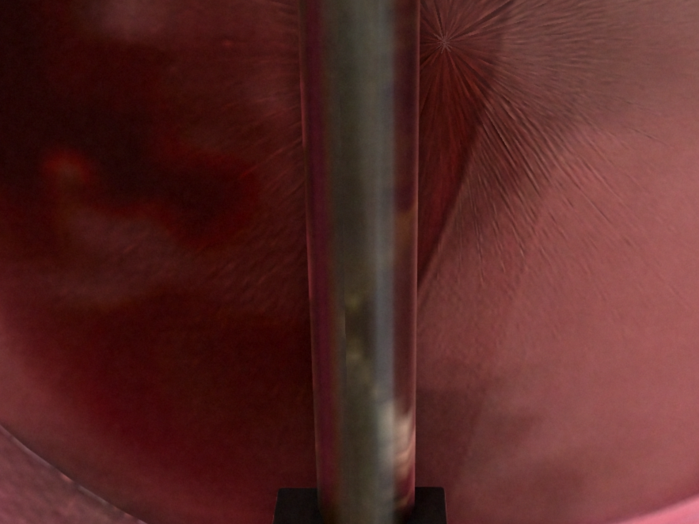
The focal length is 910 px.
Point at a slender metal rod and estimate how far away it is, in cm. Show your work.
Pixel: (375, 349)
Edges: (308, 277), (417, 277)
Apparent size = 417 − 308 = 109 px
True size ≈ 1.5 cm
Distance from the camera = focal length × true size ÷ apparent size = 910 × 1.5 ÷ 109 = 12.5 cm
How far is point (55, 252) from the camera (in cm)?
15.7
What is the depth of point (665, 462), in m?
0.170
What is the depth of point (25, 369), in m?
0.166
